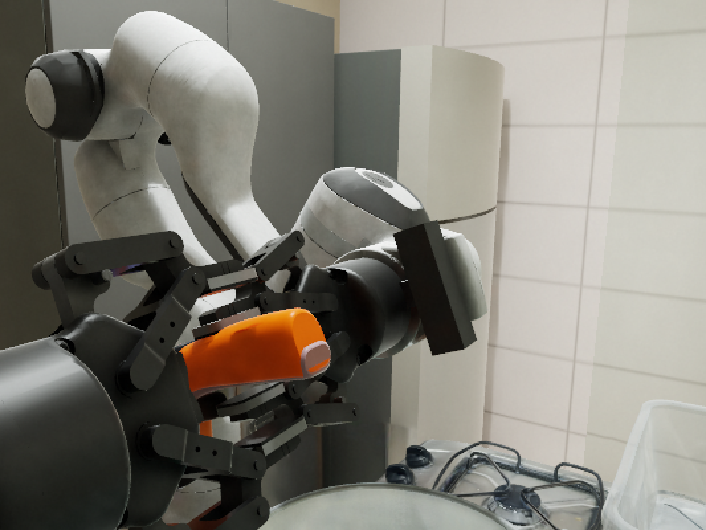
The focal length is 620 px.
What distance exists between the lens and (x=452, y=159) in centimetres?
183.5

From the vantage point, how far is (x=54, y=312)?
1.23 metres

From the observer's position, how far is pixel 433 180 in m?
1.78

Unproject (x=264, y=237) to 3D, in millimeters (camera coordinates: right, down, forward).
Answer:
(-93, -29, 645)

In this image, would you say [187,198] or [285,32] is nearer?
[187,198]

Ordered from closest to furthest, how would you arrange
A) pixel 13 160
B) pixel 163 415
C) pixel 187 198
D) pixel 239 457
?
pixel 163 415
pixel 239 457
pixel 13 160
pixel 187 198

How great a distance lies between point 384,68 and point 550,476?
4.016 feet

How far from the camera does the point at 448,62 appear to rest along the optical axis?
68.84 inches

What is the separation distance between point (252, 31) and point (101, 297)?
754 millimetres

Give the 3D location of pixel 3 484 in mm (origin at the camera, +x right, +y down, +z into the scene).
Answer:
(-95, 60, 165)

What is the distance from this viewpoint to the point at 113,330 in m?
0.24

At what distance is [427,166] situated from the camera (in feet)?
5.75

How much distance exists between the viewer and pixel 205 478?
0.903ft

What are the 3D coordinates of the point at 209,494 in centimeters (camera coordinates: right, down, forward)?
(-18.6, 29.9, 79.6)

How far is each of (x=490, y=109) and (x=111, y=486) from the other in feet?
6.53

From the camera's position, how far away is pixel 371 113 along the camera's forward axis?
6.020ft

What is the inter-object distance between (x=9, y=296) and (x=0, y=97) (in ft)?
1.36

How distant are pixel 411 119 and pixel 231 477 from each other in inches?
62.15

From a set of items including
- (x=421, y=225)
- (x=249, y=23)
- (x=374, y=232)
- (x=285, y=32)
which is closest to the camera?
(x=421, y=225)

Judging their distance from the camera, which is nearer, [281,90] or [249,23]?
[249,23]

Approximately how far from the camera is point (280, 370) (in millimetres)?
303

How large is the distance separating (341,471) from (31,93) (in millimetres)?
1721

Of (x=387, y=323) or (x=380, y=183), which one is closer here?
(x=387, y=323)
